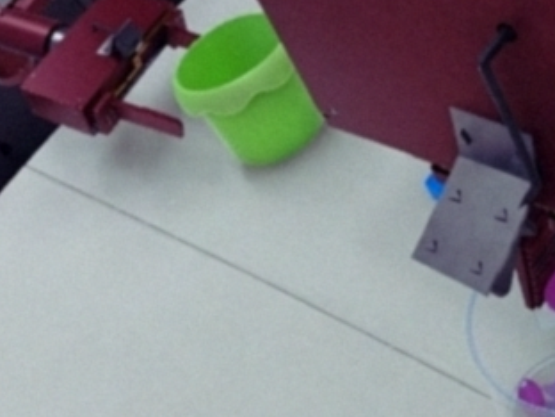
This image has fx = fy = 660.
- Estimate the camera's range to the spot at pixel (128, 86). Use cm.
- 64.6 centimetres
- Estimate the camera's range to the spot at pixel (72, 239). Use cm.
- 65.2 centimetres
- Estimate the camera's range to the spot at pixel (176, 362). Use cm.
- 48.7 centimetres
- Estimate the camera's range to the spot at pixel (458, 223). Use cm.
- 18.4 centimetres
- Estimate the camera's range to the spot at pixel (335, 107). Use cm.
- 23.0 centimetres
